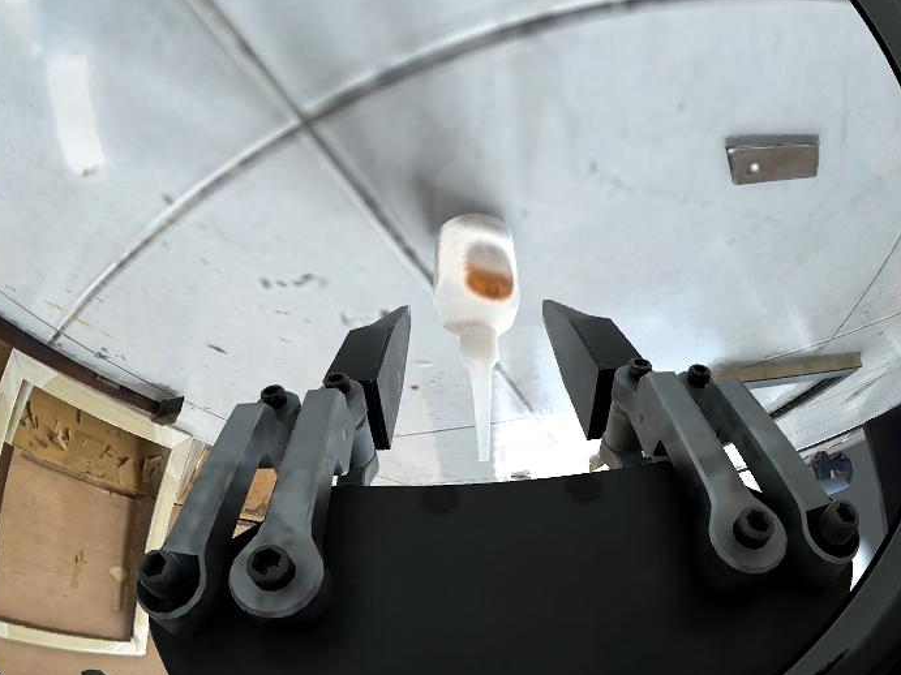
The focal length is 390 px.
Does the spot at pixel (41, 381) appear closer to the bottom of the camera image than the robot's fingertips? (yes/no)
yes

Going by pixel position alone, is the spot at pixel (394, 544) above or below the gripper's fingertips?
below

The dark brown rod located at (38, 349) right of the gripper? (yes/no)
no

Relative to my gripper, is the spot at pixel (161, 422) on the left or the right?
left

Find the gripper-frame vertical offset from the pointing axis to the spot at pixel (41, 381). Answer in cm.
down: 10.3cm

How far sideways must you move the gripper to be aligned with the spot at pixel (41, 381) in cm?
left: 43.2cm

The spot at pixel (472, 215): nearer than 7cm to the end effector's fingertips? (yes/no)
yes

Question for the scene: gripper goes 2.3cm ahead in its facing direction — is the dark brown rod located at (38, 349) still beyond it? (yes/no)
yes

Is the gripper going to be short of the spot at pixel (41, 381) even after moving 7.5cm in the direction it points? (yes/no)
no

